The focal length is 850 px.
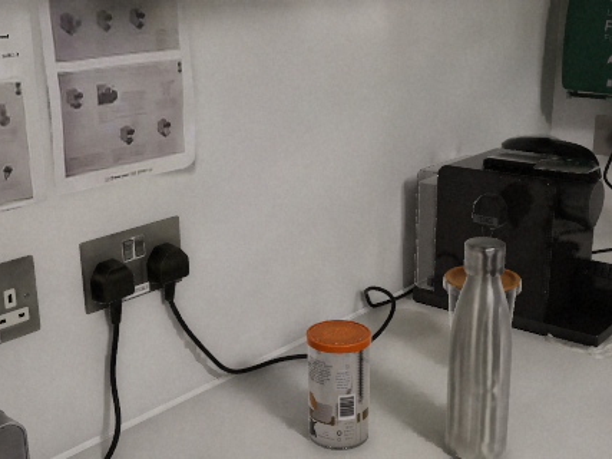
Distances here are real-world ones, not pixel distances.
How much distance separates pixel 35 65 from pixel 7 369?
1.055 ft

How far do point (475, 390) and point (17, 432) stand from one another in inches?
21.02

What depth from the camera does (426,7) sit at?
4.536 ft

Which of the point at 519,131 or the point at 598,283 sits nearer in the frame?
the point at 598,283

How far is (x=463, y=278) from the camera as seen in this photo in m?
1.17

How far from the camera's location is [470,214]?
132.7 cm

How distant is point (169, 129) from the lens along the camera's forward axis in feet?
3.33

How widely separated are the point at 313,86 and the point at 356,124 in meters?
0.12

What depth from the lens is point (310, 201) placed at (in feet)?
4.08

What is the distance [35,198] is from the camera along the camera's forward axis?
2.931 ft

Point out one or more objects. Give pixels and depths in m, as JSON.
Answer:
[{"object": "cylindrical container", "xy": [328, 413], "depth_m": 0.980}, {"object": "silver metal water bottle", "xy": [482, 409], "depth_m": 0.942}, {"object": "paper notice", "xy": [122, 79], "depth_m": 0.946}, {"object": "double wall socket", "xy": [12, 291], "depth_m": 0.890}, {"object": "water tank", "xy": [426, 202], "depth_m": 1.384}]

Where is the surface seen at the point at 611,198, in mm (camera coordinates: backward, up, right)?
(-1766, 63, 627)

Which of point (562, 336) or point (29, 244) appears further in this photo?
point (562, 336)

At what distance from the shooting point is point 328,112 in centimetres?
124.1

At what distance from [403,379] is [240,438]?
26.0 centimetres

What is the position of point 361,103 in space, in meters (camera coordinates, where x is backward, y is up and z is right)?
(-1.297, 0.190, 0.085)

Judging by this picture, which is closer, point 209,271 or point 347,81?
point 209,271

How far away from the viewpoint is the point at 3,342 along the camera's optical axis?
894mm
